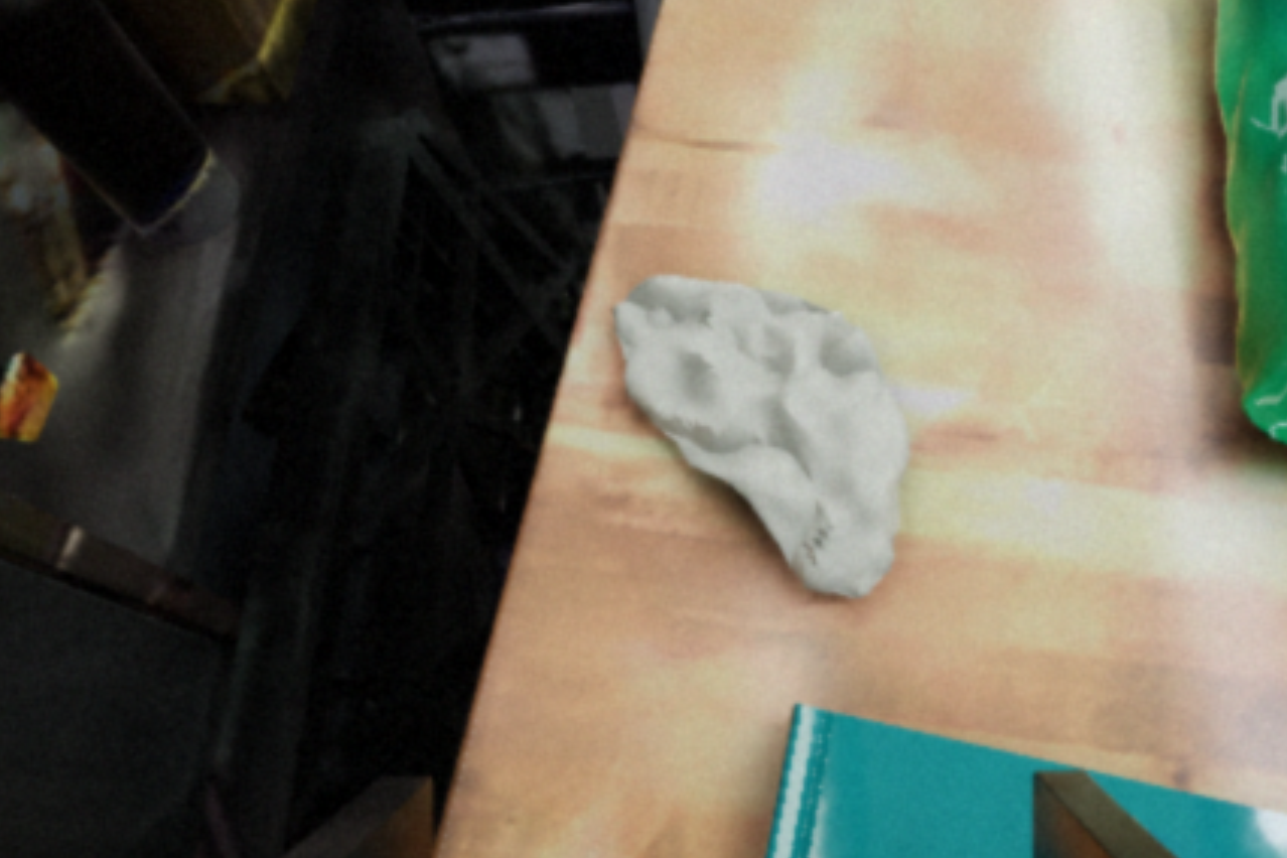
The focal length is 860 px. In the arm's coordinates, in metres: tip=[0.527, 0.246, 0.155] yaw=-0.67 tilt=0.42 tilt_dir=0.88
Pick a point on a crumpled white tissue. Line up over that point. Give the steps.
Crumpled white tissue: at (790, 424)
Spot straight below the gripper: (737, 816)
Gap right in the image ≈ 0.016 m
Gap up in the image ≈ 0.109 m
Image right, in the arm's axes = (cos(yaw), sin(yaw)) = (cos(-0.67), sin(-0.67)) = (0.784, -0.621)
Image up, in the arm's axes = (-sin(yaw), cos(yaw)) = (0.621, 0.784)
Move = gap right × image right + gap up × image up = 0.016 × (0.784, -0.621) + 0.109 × (0.621, 0.784) = (0.080, 0.076) m
Goal = tip + move = (0.527, 0.246) + (0.080, 0.076) = (0.607, 0.322) m
Length of the move = √(0.080² + 0.076²) = 0.110 m
Lined up before the move (within 0.02 m)? 0.110 ≥ 0.02, so no
